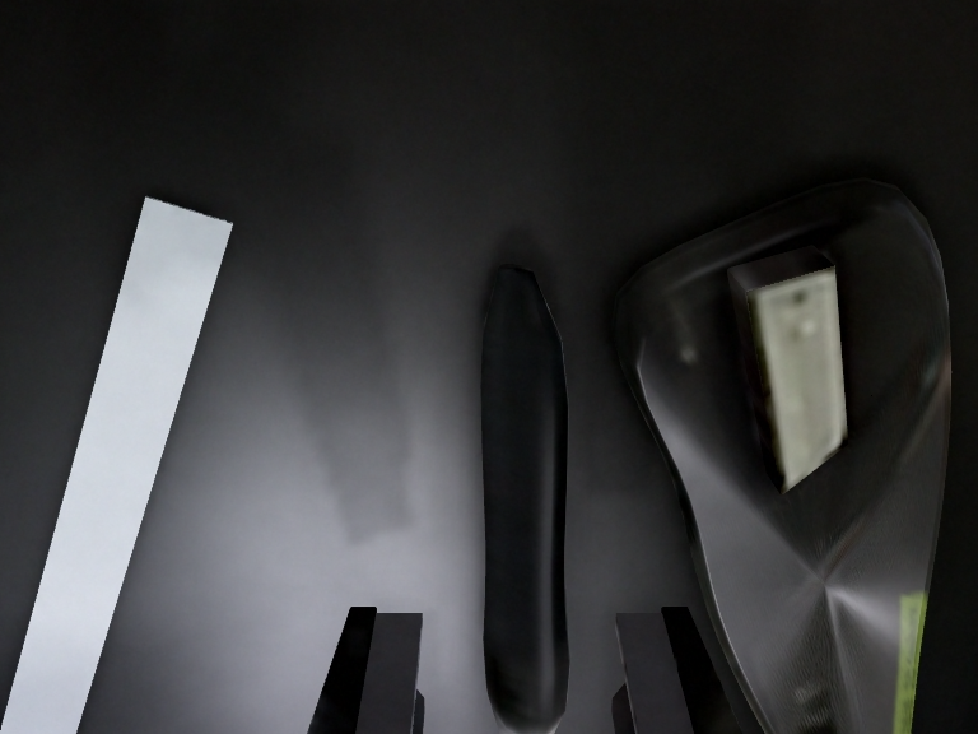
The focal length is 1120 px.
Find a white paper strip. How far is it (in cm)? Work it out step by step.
Location: (98, 553)
Opposite edges: (72, 464), (151, 486)
Apparent size = sqrt((151 - 72)^2 + (486 - 464)^2) = 82 px
Physical size ≈ 1.3 cm
Distance = focal length * physical size / apparent size = 1120 * 1.3 / 82 = 17.8 cm
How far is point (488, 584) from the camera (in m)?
0.20
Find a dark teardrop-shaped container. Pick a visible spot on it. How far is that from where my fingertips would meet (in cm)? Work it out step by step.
Where the fingertips would meet: at (518, 662), depth ≈ 18.4 cm
Dark teardrop-shaped container: at (783, 344), depth ≈ 17.4 cm
Forward = object depth - fingertip depth = 17.4 - 18.4 = -1.0 cm
Right of the fingertips ≈ 4.1 cm
Down from the fingertips ≈ -5.2 cm
Straight-line distance = sqrt(forward^2 + right^2 + down^2) = sqrt((-1.0)^2 + 4.1^2 + (-5.2)^2) = 6.7 cm
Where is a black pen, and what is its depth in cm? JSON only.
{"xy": [527, 390], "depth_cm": 17.9}
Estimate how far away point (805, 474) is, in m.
0.19
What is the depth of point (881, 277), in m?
0.18
